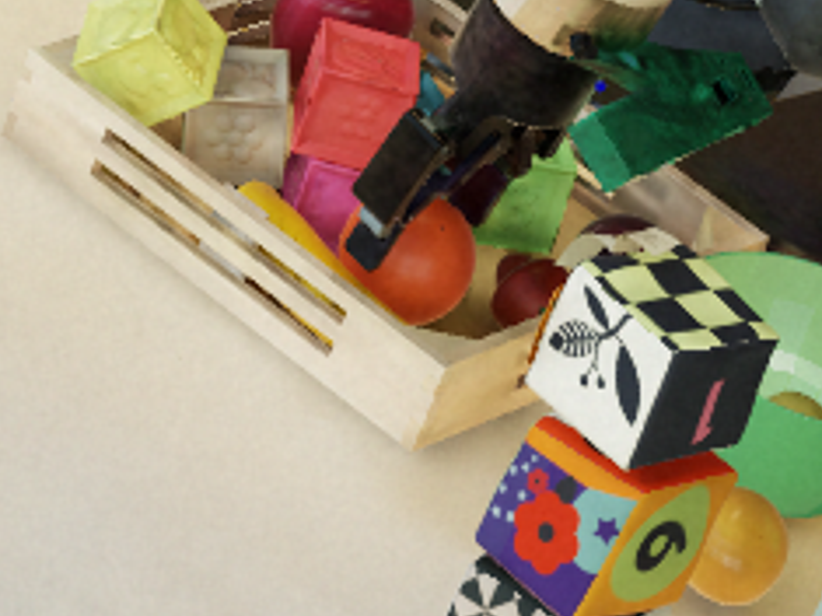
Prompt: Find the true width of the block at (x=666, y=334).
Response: Somewhere near 0.12 m.

